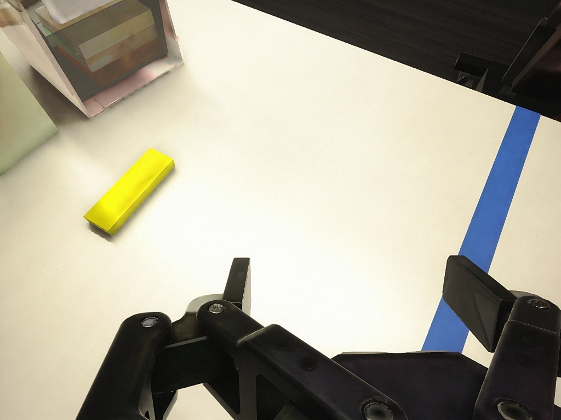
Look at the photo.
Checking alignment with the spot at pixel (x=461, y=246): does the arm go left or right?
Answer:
right
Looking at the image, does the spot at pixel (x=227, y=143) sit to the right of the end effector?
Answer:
no
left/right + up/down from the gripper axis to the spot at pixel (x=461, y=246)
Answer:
113mm right and 34mm down
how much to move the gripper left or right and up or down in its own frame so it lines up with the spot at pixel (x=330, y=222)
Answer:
14mm right and 20mm down
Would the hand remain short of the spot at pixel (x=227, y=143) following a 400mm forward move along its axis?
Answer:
no
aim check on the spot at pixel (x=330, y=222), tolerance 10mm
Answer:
no
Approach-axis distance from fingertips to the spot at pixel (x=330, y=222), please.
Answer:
115mm
